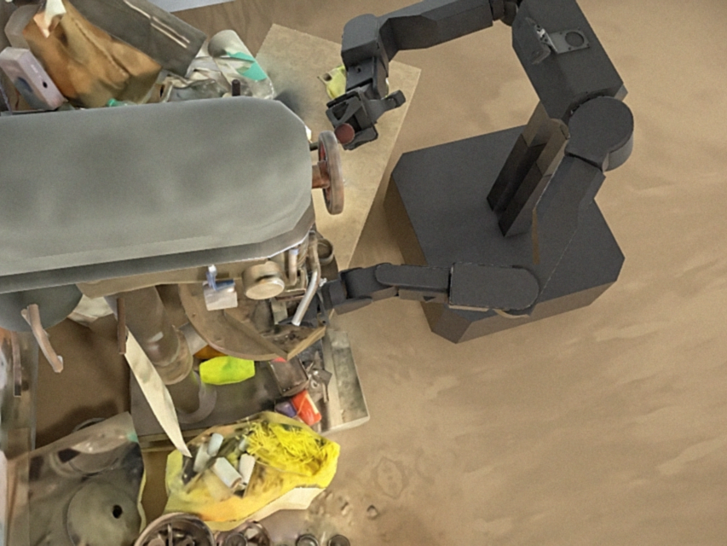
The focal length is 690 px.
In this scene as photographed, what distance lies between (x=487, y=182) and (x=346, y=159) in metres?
0.493

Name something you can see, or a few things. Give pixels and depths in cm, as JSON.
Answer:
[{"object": "red-orange packet", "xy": [304, 400], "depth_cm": 191.8}, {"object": "pinkish box", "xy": [49, 98], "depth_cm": 186.6}, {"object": "red handwheel", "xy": [328, 142], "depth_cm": 109.1}]

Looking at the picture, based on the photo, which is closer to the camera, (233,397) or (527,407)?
(233,397)

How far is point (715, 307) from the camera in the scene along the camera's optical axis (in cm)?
240.8

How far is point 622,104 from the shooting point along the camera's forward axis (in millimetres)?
1360

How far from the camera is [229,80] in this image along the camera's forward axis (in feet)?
6.636

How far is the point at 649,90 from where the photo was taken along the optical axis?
2.777 m

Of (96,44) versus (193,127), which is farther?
(96,44)

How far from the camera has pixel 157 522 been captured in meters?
1.600

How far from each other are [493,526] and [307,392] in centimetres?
68.7

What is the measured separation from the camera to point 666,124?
106.87 inches

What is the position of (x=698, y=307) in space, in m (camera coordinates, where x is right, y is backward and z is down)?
(1.146, -2.401, 0.118)

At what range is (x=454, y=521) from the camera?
203.1 centimetres

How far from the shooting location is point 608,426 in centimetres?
219.7

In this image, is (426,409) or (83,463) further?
(426,409)

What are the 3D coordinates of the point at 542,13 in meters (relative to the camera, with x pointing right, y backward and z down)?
(0.375, -1.458, -0.545)

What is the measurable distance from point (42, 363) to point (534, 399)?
152.6 cm

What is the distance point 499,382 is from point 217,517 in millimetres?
993
